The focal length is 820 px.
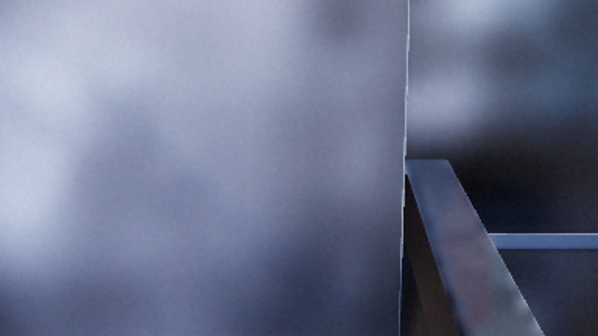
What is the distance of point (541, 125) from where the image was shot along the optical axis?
0.294 ft

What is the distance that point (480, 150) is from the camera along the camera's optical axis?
90 millimetres

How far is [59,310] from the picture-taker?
0.060 meters

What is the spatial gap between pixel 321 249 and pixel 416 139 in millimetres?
32

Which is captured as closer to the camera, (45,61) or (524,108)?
(45,61)

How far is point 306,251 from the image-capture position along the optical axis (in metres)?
0.061

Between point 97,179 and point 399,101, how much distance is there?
23mm

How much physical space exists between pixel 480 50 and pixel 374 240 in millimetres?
35

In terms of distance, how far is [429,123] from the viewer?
0.292 feet

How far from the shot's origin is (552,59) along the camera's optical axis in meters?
0.088

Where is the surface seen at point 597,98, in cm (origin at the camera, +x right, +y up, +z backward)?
(3.2, 0.7, -8.9)

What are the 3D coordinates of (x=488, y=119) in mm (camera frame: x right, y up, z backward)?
(20, 5, -89)

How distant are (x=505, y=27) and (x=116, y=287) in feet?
0.166

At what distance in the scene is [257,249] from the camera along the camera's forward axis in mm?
60

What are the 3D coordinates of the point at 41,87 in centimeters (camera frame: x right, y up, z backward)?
(-1.8, 0.6, -5.8)

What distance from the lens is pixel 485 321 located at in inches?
2.22

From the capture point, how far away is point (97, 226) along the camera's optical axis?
0.060 metres

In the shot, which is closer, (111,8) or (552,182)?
(111,8)

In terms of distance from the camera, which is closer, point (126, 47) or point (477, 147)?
point (126, 47)

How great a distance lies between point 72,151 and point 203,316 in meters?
0.016

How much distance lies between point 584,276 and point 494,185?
1.5 centimetres
